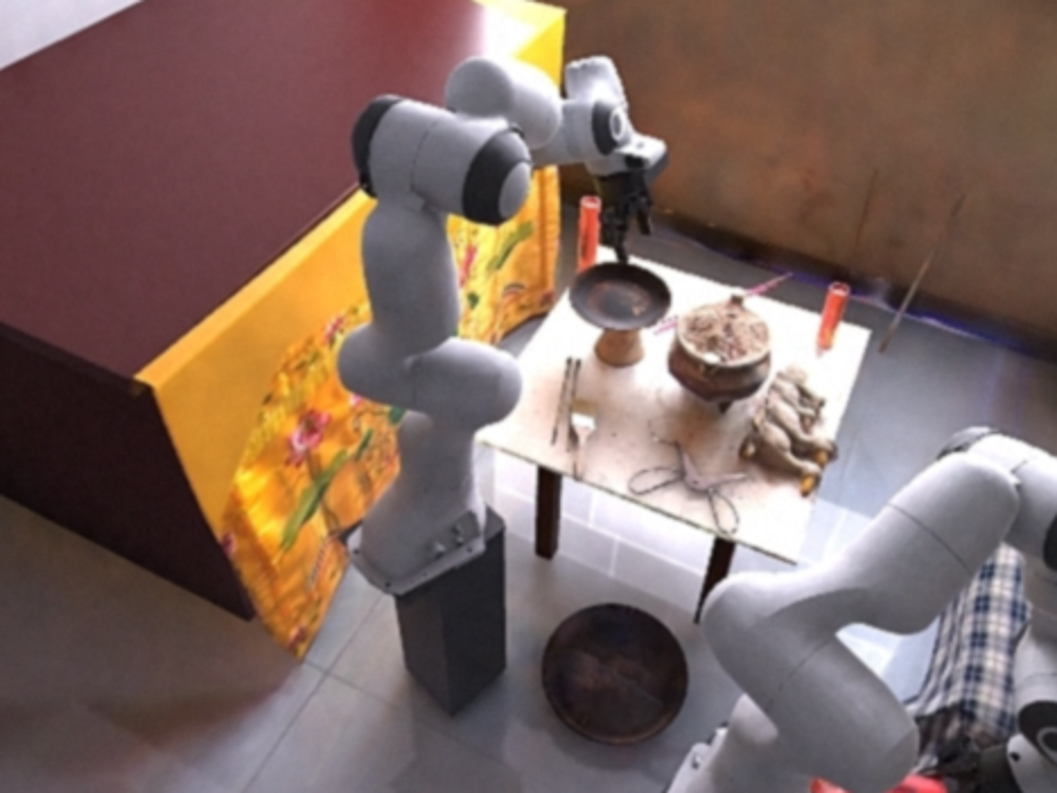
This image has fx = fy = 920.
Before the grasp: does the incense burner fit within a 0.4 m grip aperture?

Yes

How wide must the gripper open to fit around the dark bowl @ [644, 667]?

~0.28 m

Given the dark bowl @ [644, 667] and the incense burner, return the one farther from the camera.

The dark bowl

